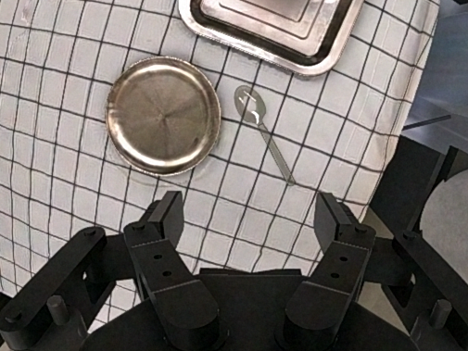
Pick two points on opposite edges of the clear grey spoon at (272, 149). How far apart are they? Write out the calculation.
Real span ≈ 13.3 cm
Edges: (240, 85), (290, 186)
Apparent span = sqrt((290 - 240)^2 + (186 - 85)^2) = 113 px
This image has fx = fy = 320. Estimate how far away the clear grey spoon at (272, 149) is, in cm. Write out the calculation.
Distance from the camera = focal length * real span / apparent span = 320 * 13.3 / 113 = 37.7 cm
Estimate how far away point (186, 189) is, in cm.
38.5
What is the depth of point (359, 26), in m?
0.31
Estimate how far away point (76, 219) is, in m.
0.40
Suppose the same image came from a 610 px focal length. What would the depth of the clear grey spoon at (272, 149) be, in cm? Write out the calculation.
Distance from the camera = focal length * real span / apparent span = 610 * 13.3 / 113 = 71.8 cm
